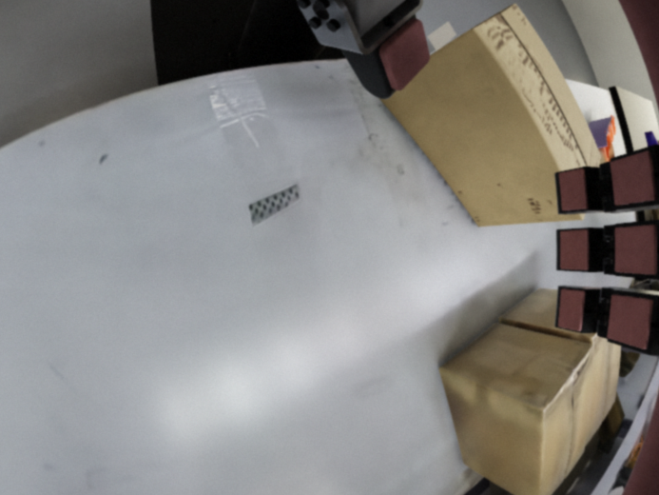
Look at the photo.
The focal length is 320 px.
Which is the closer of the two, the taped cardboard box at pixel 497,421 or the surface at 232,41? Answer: the taped cardboard box at pixel 497,421
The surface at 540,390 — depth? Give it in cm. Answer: 21.9 centimeters
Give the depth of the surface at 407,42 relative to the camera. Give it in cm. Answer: 9.0 centimeters
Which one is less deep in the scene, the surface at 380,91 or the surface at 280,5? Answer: the surface at 380,91
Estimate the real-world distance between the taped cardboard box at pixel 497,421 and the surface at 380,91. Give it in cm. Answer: 31.3 centimeters
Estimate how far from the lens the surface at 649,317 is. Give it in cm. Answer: 9.2 centimeters
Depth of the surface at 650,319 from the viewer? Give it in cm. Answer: 9.2 centimeters
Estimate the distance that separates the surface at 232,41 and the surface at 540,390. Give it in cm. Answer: 83.4 centimeters
